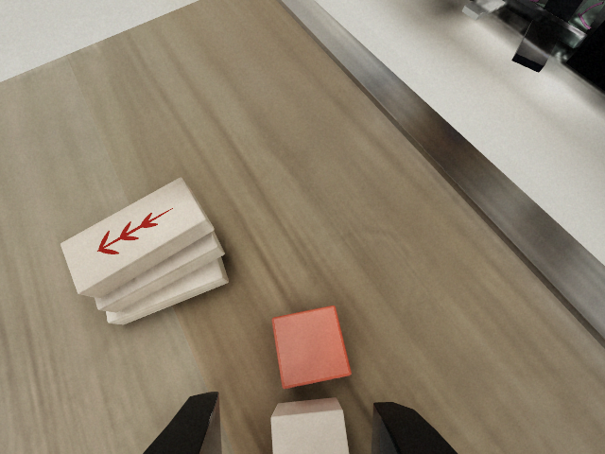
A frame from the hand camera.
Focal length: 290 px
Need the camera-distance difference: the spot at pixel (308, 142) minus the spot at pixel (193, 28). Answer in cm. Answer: -4.5 centimeters
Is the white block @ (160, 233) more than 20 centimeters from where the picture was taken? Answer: no
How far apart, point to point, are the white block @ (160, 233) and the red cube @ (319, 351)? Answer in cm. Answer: 8.6 centimeters
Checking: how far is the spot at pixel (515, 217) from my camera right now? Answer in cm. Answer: 16.9 centimeters
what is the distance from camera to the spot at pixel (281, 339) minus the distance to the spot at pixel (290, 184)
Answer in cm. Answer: -6.0 centimeters
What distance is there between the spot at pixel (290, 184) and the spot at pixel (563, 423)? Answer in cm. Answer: 17.7 centimeters
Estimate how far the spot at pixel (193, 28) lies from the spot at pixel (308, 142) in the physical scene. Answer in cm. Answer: 15.3 centimeters
